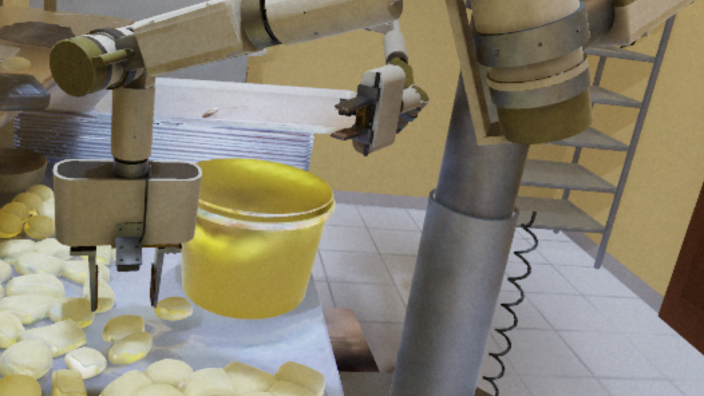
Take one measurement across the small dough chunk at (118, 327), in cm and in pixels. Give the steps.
Real span: about 4.9 cm
Edge pixels: (102, 334), (142, 318)
Span in the image = sqrt((142 - 102)^2 + (334 - 318)^2) = 43 px
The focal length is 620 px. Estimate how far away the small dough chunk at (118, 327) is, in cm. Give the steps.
Distance from the camera = focal length * real span / span in the image = 620 * 4.9 / 43 = 70.7 cm
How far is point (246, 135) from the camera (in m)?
1.291
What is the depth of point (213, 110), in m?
1.345
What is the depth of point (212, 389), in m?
0.635
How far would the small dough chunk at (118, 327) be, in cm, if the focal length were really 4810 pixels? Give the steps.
Distance from the camera = focal length * real span / span in the image = 4810 * 4.9 / 43 = 548.1 cm
